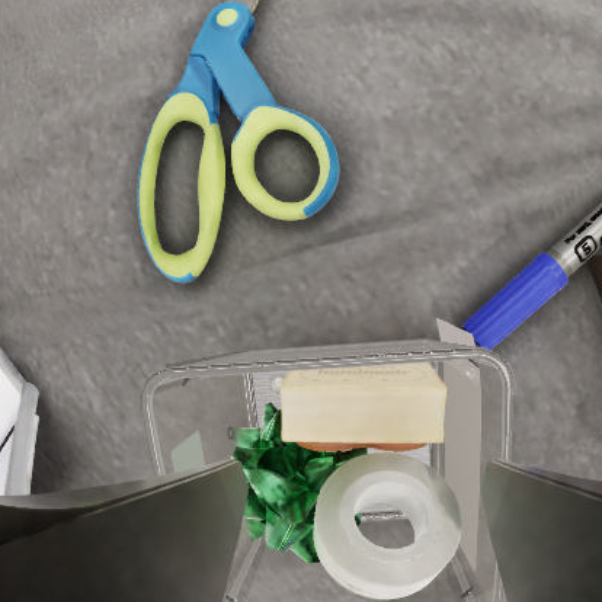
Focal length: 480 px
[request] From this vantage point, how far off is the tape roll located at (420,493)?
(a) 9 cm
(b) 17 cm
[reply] b
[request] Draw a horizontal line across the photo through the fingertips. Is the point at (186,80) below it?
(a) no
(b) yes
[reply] a
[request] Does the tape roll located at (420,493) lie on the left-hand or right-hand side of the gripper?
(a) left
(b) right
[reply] b
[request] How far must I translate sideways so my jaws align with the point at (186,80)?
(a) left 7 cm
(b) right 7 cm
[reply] a
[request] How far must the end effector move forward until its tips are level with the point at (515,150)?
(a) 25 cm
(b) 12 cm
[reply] b
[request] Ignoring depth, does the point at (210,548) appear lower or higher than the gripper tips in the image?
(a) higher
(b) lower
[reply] b
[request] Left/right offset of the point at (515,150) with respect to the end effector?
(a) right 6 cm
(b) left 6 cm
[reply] a
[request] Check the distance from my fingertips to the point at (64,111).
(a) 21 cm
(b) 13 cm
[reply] a
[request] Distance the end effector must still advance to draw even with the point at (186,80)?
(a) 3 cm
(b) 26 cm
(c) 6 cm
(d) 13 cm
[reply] d
